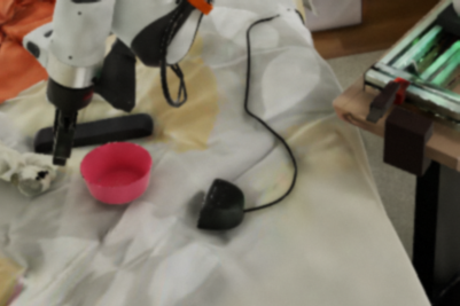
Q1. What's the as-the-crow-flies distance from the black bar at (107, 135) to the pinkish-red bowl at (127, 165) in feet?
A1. 0.4 feet

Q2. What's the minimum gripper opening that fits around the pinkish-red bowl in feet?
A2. 0.4 feet

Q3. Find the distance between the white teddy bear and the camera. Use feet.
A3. 9.3 feet

